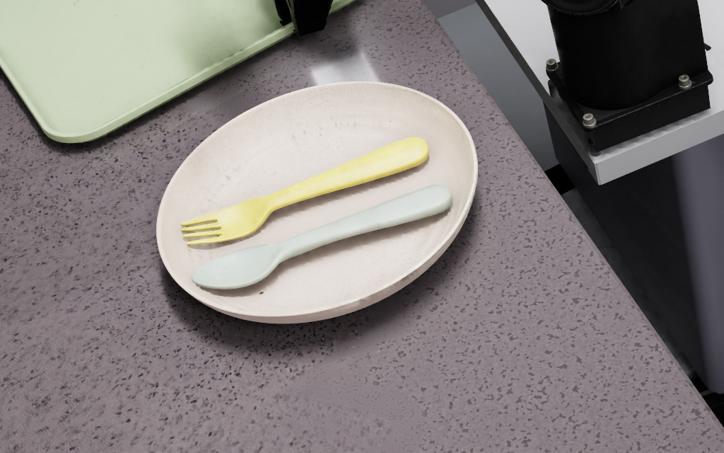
Question: Now determine: the spot at (182, 83) or the spoon at (235, 272), which is farther from the camera? Tell me briefly.
Answer: The spot at (182, 83) is the more distant one.

Question: Now determine: the spot at (690, 275) or the yellow fork at (230, 223), which is farther from the camera? Tell me briefly.
Answer: The spot at (690, 275) is the more distant one.

Question: Now determine: the spot at (203, 62) or the spot at (676, 295), which is farther from the camera? Tell me briefly.
Answer: The spot at (676, 295) is the more distant one.

